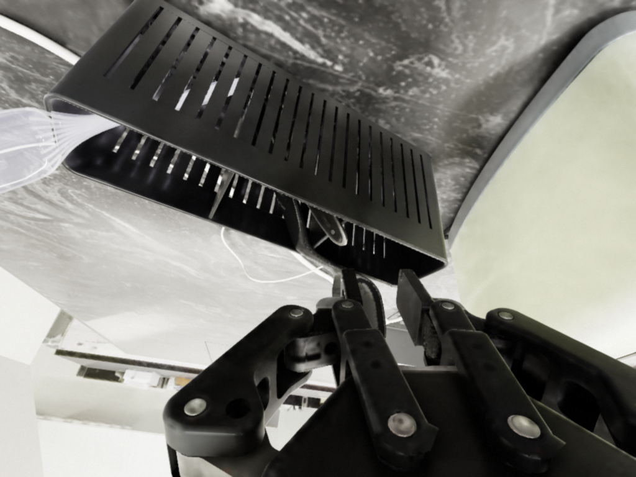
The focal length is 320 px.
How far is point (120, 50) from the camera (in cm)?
17.2
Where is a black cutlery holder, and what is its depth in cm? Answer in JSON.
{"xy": [98, 82], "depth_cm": 15.6}
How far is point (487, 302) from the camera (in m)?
0.279
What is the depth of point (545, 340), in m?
0.104
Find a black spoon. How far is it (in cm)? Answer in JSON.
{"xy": [290, 214], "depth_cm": 23.6}
